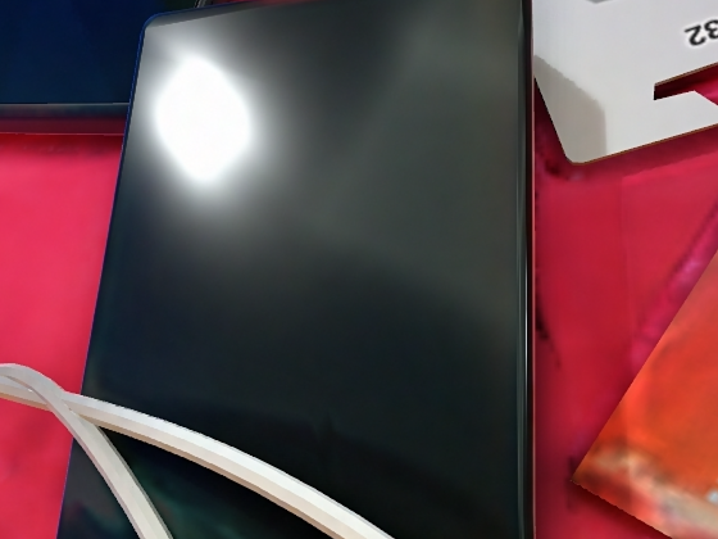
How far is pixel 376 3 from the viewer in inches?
4.20

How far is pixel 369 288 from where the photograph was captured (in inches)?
3.41

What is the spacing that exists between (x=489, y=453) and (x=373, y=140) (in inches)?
1.84

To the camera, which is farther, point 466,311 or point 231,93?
point 231,93

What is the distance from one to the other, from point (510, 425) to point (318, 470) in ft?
0.076

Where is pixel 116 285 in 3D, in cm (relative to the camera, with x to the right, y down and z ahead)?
(-3.7, 0.2, 9.5)

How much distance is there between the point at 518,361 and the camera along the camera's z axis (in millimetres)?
78

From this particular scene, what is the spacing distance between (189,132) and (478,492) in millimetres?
69

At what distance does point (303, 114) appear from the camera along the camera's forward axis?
10.1 centimetres

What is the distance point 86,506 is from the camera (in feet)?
0.267

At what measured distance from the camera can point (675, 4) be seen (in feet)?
0.381

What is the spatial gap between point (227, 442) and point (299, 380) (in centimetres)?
1.2

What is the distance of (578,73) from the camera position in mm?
115

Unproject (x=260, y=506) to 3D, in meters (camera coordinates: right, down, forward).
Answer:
(-0.012, 0.029, 0.077)

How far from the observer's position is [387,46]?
0.337ft

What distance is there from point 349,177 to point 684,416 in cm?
5.5

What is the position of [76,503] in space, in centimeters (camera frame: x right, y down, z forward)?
(-3.9, 3.2, 8.2)

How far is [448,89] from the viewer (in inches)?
3.84

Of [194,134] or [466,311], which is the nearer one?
[466,311]
